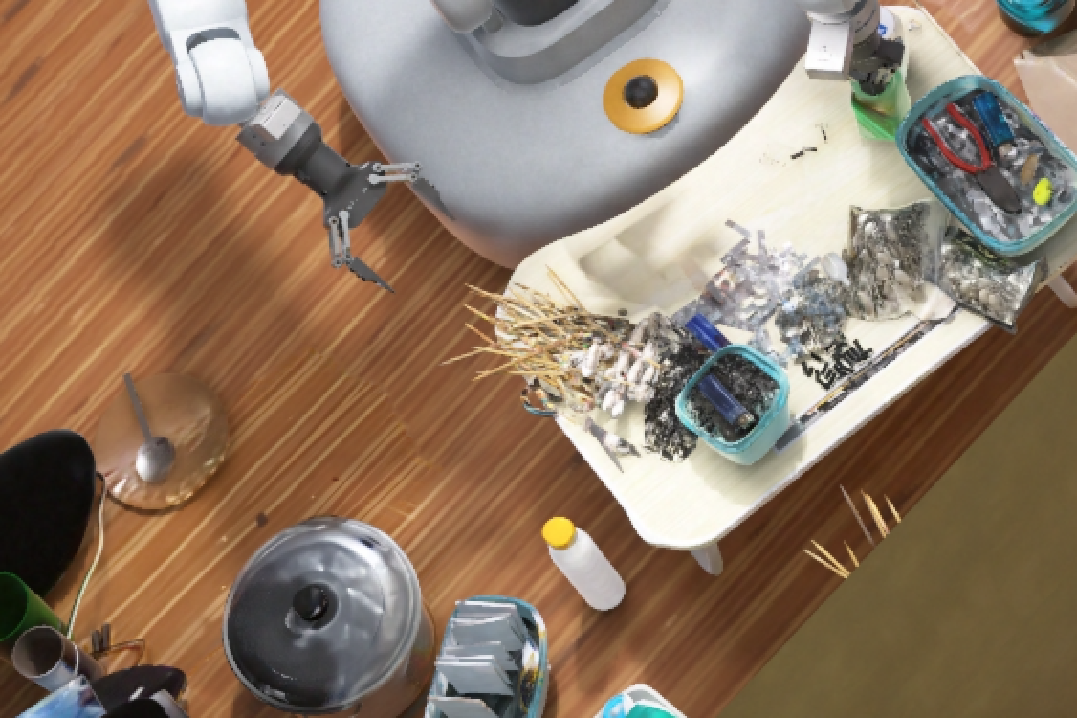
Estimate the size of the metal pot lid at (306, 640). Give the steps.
True size ≈ 23.3 cm
Endpoints: (274, 706), (363, 528)
Apparent size = √((363 − 274)² + (706 − 528)²) = 199 px
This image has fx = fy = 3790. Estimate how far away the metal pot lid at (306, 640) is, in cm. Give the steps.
Distance = focal length × true size / apparent size = 3790 × 23.3 / 199 = 443.8 cm
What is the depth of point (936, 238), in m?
4.224
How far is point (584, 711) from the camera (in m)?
4.440
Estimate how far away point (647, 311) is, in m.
4.303
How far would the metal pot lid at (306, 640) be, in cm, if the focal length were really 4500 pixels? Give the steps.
Distance = focal length × true size / apparent size = 4500 × 23.3 / 199 = 526.9 cm
